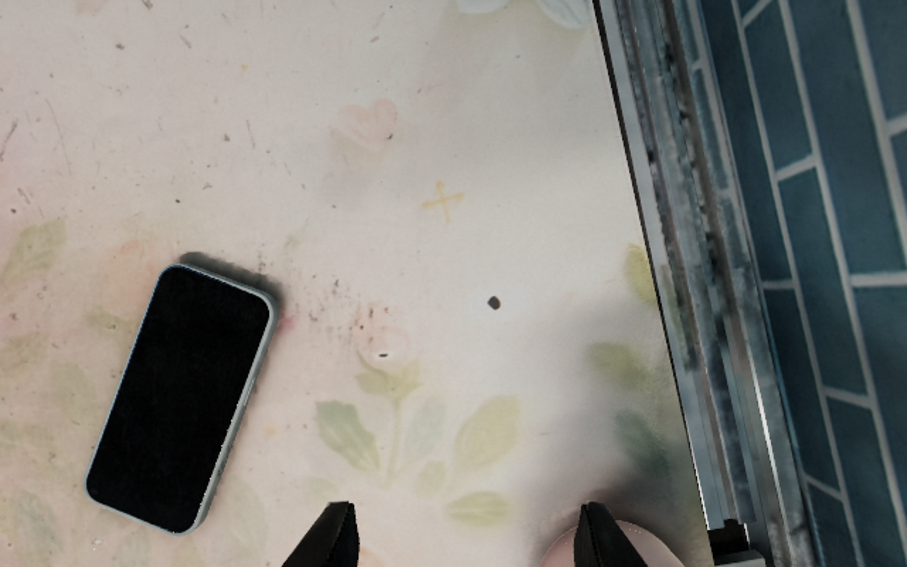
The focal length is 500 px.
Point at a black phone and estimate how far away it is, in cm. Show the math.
Position in the image: (176, 448)
Opposite edges: (134, 515), (220, 280)
Size in the image = √((220 - 134)² + (515 - 280)²) = 250 px
Actual size ≈ 14.5 cm
Depth = focal length · actual size / size in the image = 500 · 14.5 / 250 = 29.0 cm
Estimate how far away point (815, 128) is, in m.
0.249
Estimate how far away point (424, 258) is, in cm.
30.1
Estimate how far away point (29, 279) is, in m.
0.310
